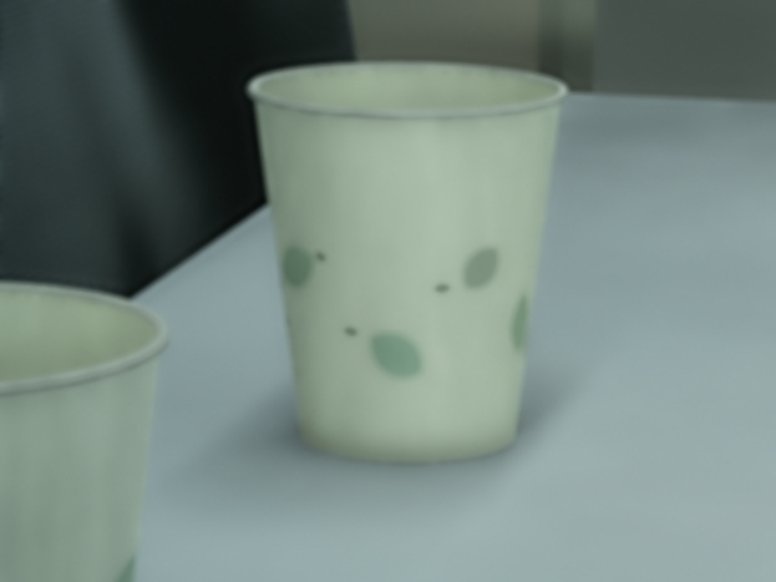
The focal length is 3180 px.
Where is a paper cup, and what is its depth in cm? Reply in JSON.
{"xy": [380, 187], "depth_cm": 71.3}
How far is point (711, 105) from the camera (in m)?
1.26
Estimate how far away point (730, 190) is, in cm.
108.5
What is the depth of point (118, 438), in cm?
48.0
